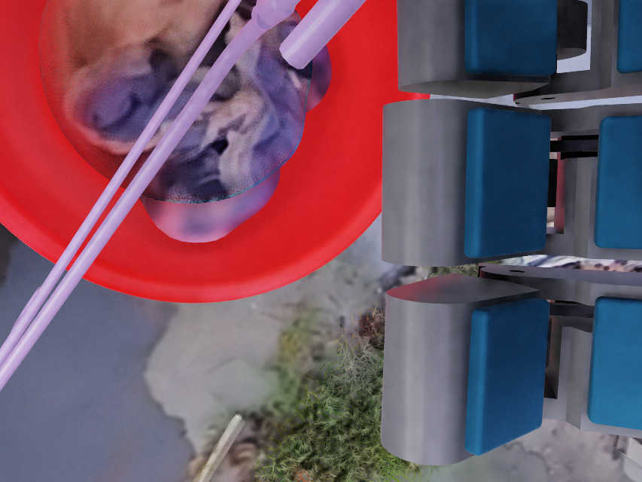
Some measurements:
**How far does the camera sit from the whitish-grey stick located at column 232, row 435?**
45 inches

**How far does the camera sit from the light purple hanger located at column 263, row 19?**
6 inches

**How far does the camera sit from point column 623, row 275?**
4 inches

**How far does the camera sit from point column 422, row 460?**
3 inches

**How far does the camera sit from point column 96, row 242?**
8 inches

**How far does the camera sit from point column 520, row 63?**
4 inches

